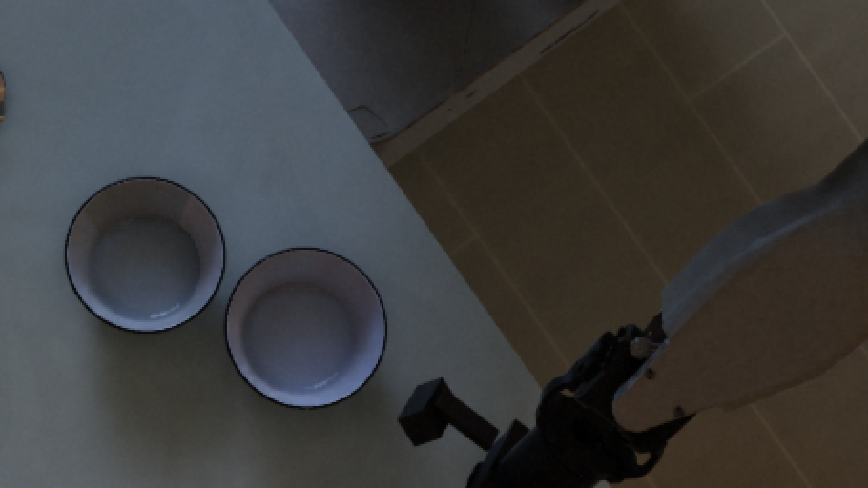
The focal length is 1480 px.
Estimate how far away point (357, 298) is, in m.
1.092
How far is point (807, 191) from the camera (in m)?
0.897
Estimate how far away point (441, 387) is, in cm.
102.4
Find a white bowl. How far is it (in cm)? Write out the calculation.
Location: (281, 305)
Edges: (248, 270), (364, 386)
Span in pixels = sqrt((364 - 248)**2 + (386 - 270)**2) = 164 px
True span ~ 11.7 cm
Distance from the camera = focal length * true span / span in pixels = 1480 * 11.7 / 164 = 105.6 cm
